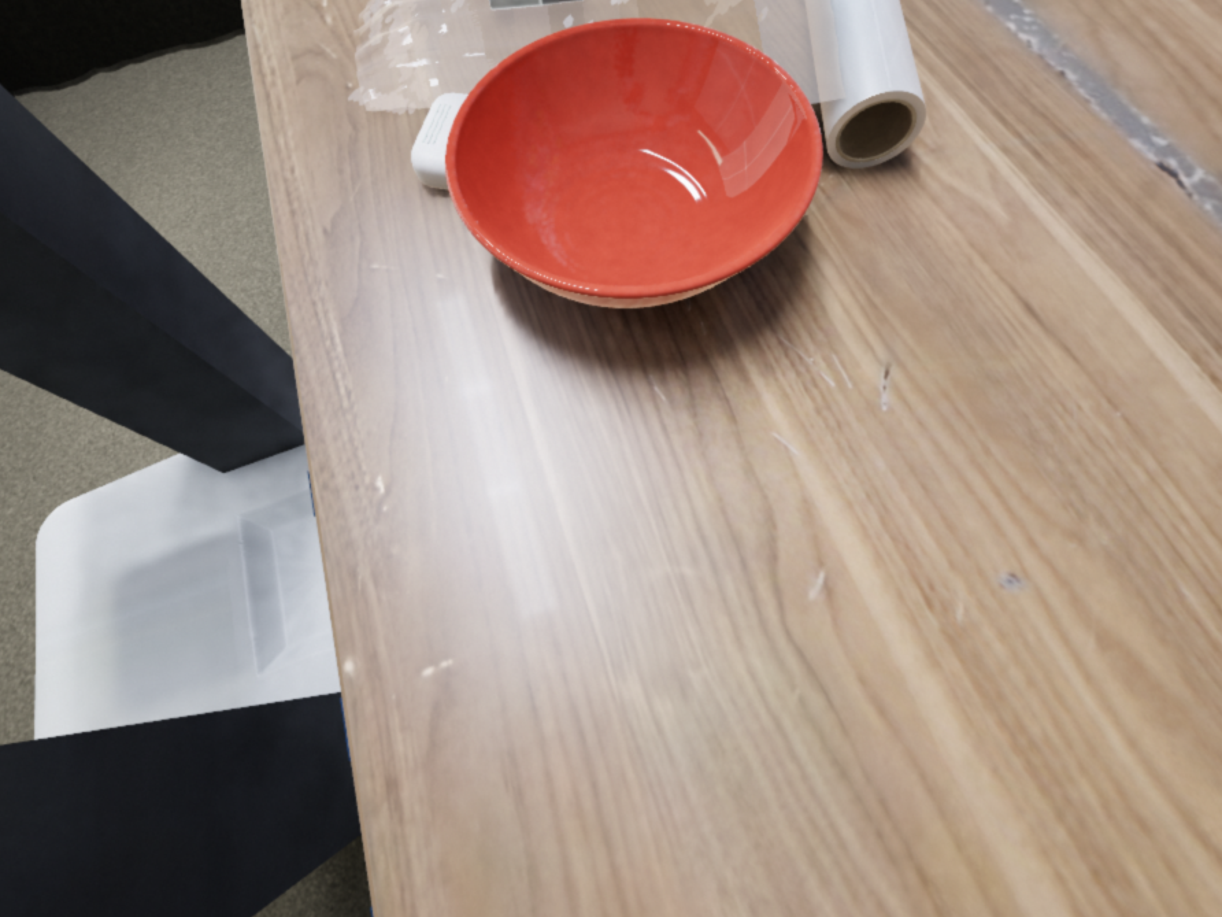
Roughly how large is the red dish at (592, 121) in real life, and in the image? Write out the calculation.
Physical span ≈ 16.4 cm
Edge pixels: (475, 238), (793, 79)
Span in the image = sqrt((793 - 475)^2 + (238 - 79)^2) = 356 px
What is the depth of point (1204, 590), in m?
0.209
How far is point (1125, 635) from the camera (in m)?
0.205
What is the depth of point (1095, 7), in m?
0.329
